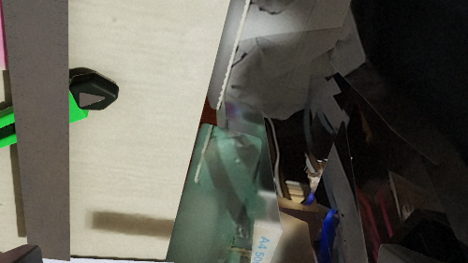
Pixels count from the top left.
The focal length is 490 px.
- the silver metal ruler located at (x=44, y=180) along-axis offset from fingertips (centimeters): 12.6
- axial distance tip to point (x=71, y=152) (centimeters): 13.2
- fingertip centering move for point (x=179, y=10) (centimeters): left 1.2, up 4.9
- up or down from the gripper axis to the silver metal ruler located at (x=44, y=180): down
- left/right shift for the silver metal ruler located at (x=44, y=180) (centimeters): left 8.7
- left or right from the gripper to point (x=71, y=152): left
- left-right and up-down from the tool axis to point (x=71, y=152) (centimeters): left 7.3, down 3.0
